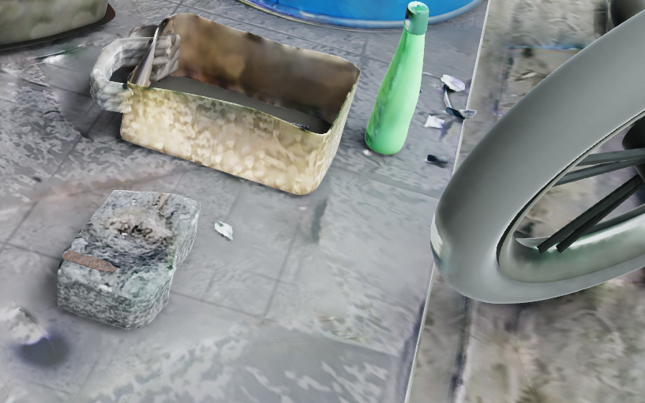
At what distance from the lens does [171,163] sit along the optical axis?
1.240 meters

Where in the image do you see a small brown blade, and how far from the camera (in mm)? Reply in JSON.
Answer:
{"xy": [95, 263], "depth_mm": 1006}

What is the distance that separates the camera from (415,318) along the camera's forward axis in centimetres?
111.0

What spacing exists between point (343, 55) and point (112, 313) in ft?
2.174

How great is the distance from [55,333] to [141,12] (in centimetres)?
65.8

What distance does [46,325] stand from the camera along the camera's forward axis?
1008 millimetres

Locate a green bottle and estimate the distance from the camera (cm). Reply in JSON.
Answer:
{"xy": [389, 113], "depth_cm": 128.7}

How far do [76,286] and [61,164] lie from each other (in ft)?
0.835

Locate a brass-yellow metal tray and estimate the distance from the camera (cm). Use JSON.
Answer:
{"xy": [193, 117], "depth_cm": 122.0}

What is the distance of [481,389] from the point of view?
109.6 cm

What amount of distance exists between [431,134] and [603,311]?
35.3 cm

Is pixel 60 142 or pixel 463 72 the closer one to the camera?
pixel 60 142

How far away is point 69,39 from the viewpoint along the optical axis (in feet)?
4.625

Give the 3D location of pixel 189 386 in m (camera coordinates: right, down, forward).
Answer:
(-0.135, 0.187, 0.981)

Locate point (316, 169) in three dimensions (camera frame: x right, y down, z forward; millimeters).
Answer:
(-7, -41, 1214)

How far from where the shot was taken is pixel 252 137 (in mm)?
1217

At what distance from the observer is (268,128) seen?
120.3 centimetres

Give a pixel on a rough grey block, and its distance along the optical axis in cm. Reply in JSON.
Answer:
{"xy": [137, 241], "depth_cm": 105.8}

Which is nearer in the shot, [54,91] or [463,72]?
[54,91]

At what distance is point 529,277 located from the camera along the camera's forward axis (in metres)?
1.100

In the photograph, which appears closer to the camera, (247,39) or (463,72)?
(247,39)
